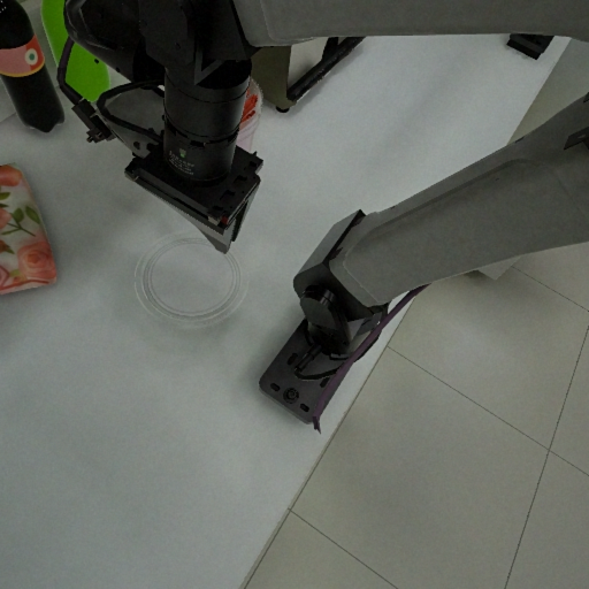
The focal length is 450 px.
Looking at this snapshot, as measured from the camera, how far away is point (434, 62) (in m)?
0.785

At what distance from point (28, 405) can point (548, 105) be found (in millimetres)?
1242

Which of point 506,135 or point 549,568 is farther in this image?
point 549,568

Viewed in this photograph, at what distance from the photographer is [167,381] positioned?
462 mm

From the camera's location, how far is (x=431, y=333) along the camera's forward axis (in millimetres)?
1573

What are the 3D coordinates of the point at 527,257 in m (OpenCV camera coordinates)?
(0.928, -0.149, 1.796)

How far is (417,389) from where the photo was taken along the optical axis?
146.7 cm

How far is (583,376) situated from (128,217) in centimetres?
163.7

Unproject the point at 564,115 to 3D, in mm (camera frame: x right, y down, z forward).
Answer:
(131, -87, 219)

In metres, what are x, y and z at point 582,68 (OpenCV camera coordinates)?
(0.645, -0.506, 1.010)

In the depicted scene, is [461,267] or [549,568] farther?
[549,568]

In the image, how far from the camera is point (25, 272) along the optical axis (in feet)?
1.589

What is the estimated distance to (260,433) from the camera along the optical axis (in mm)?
451

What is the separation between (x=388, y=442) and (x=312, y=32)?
131.9cm

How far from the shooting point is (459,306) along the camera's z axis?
164.1cm

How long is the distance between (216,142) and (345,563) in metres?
1.220

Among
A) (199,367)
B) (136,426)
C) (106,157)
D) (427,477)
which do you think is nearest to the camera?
(136,426)

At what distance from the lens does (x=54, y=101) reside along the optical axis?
1.841 feet

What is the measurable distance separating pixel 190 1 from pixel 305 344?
1.065 feet

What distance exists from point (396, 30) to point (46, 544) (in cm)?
45.6

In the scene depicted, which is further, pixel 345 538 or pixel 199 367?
pixel 345 538

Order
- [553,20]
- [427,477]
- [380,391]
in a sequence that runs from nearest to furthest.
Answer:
1. [553,20]
2. [427,477]
3. [380,391]

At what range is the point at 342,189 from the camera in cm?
61.8
